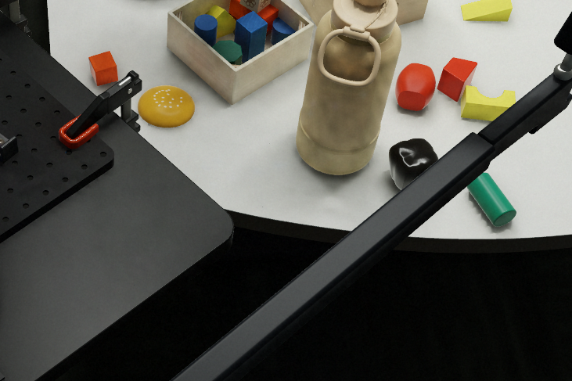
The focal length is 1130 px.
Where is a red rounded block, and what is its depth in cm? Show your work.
Pixel: (414, 88)
Edges: (409, 109), (420, 64)
Size in the image = sqrt((420 - 409)**2 + (109 - 64)**2) = 46 px
True size ~ 5.8 cm
Distance from the camera = focal length * true size / size in the image = 1130 * 5.8 / 46 = 142.5 cm
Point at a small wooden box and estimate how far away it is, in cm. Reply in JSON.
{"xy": [235, 79], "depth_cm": 138.2}
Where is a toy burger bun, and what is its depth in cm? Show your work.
Pixel: (157, 109)
Edges: (137, 106), (194, 106)
Size in the image = 194 - 137 = 57 px
True size ~ 7.1 cm
Distance from the camera = focal length * true size / size in the image = 1130 * 7.1 / 57 = 140.8 cm
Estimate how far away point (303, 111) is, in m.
1.316
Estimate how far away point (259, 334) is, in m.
0.584
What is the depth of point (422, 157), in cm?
130.4
